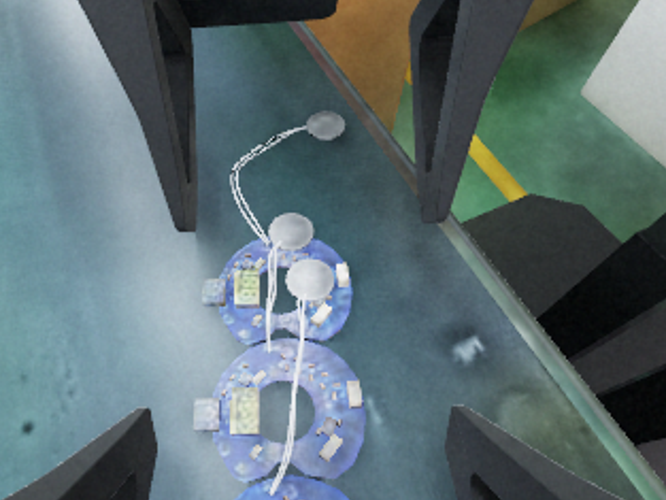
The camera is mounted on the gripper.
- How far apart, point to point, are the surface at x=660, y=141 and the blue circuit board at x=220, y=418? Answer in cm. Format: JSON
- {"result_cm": 142.9}
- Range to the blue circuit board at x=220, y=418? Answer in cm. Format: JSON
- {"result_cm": 13.4}
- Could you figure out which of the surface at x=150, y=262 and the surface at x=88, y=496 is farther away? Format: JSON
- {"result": "surface at x=150, y=262"}
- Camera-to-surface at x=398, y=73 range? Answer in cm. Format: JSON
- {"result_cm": 106.9}
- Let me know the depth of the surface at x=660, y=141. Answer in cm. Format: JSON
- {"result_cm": 126.3}
